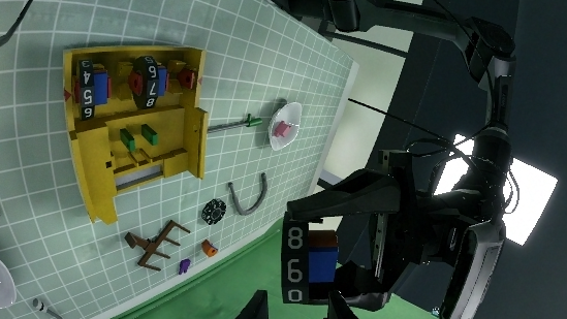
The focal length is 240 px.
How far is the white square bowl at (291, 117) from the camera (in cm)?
65.6
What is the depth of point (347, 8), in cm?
37.8
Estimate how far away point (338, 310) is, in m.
0.086
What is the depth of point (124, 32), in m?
0.216
